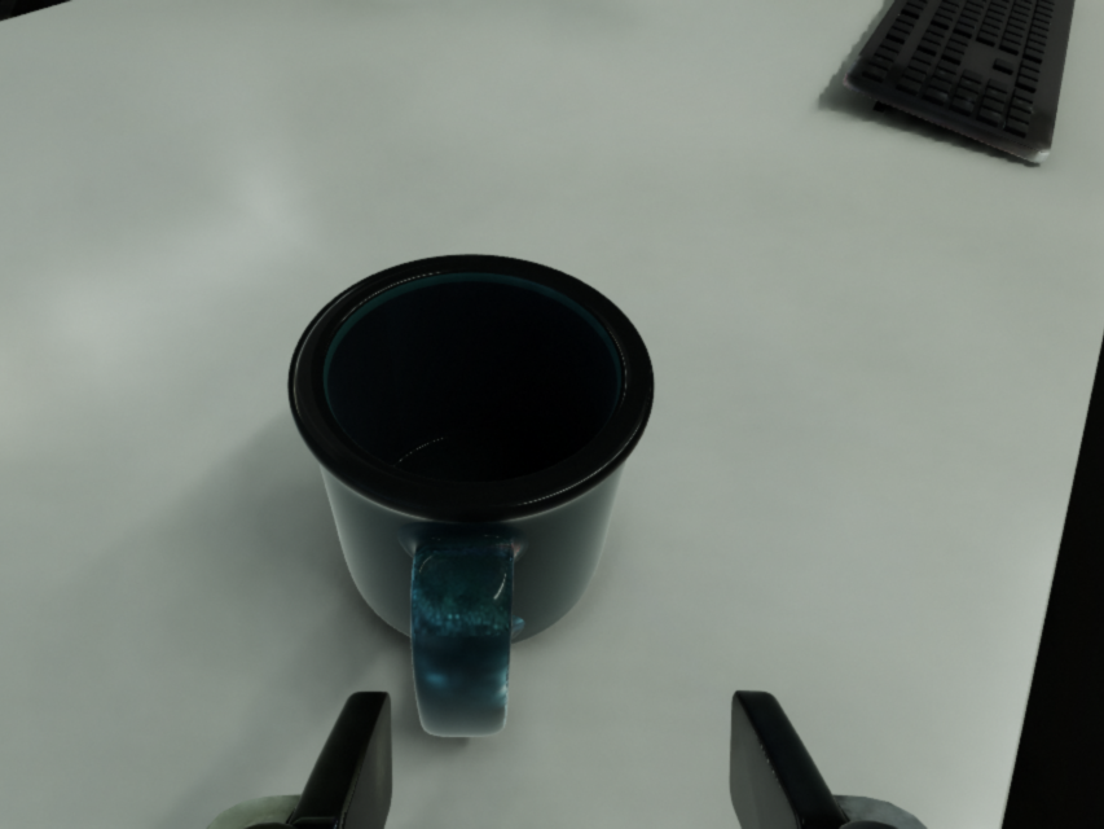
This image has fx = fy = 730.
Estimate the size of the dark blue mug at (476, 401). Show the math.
Real size ≈ 12.6 cm
Edge pixels: (423, 259), (558, 621)
Size in the image = √((558 − 423)² + (621 − 259)²) = 386 px
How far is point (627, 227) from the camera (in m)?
0.422
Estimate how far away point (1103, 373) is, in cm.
163.1
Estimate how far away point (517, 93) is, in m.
0.526
